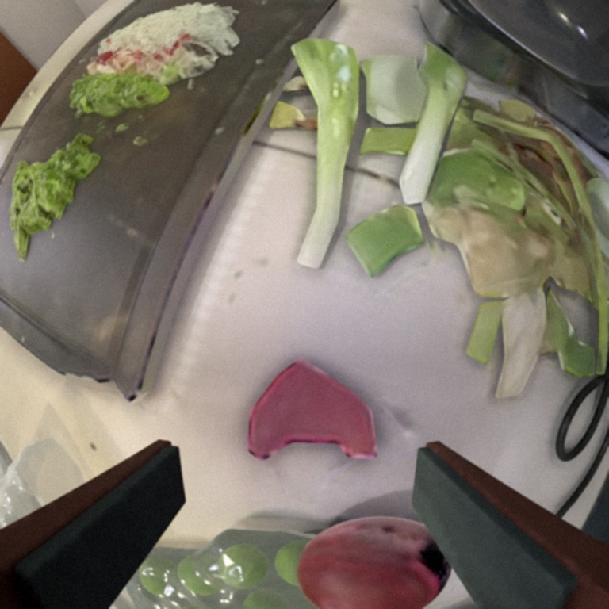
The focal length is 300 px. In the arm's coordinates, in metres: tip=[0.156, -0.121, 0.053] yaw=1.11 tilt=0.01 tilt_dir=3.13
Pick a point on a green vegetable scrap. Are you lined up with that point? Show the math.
Green vegetable scrap: at (485, 327)
Where the gripper would land: (300, 431)
Error right in the image ≈ 0.089 m
Error up in the image ≈ 0.043 m
Image right, in the arm's axes = (cos(yaw), sin(yaw)) = (cos(1.11), sin(1.11)) = (0.445, 0.896)
Image up, in the arm's axes = (-sin(yaw), cos(yaw)) = (-0.896, 0.445)
Move = error right · image right + error up · image up = 0.089 · (0.445, 0.896) + 0.043 · (-0.896, 0.445) = (0.001, 0.099) m
Goal = tip + move = (0.156, -0.121) + (0.001, 0.099) = (0.157, -0.022) m
Length of the move = √(0.001² + 0.099²) = 0.099 m
Lined up (within 0.02 m)? 0.099 ≥ 0.02, so no
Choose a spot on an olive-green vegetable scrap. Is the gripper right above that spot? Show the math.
Olive-green vegetable scrap: at (522, 109)
Where the gripper would land: (300, 431)
Error right in the image ≈ 0.138 m
Error up in the image ≈ 0.176 m
Image right, in the arm's axes = (cos(yaw), sin(yaw)) = (cos(1.11), sin(1.11)) = (0.445, 0.896)
Image up, in the arm's axes = (-sin(yaw), cos(yaw)) = (-0.896, 0.445)
Move = error right · image right + error up · image up = 0.138 · (0.445, 0.896) + 0.176 · (-0.896, 0.445) = (-0.096, 0.202) m
Goal = tip + move = (0.156, -0.121) + (-0.096, 0.202) = (0.060, 0.081) m
Length of the move = √((-0.096)² + 0.202²) = 0.224 m
Lined up (within 0.02 m)? 0.224 ≥ 0.02, so no
